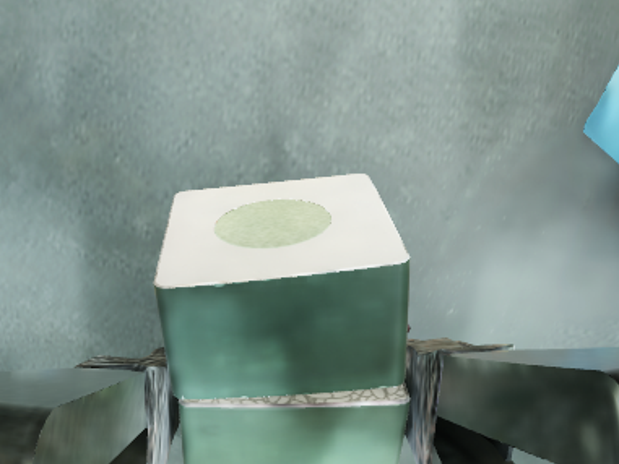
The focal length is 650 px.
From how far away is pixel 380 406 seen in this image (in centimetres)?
10.1

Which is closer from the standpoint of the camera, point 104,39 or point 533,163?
point 104,39

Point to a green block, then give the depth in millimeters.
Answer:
(314, 266), 91 millimeters

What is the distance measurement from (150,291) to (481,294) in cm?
9.4

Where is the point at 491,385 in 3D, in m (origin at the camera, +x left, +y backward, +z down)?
(-0.023, -0.077, 0.019)

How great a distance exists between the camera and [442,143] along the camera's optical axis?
0.163 metres

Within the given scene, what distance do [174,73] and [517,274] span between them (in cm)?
11.1

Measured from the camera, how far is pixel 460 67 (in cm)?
15.6

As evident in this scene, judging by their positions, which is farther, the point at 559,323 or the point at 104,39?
the point at 559,323

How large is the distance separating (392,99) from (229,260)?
80 millimetres

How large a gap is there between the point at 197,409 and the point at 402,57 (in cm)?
9.8

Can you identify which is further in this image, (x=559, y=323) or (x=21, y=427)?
(x=559, y=323)

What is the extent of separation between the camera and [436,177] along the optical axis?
0.167 meters

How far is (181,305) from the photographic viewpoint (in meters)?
0.089

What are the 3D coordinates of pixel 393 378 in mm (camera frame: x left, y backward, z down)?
(-13, -99, 23)

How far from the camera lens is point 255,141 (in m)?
0.159

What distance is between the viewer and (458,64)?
155 millimetres

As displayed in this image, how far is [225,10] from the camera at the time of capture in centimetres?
14.5
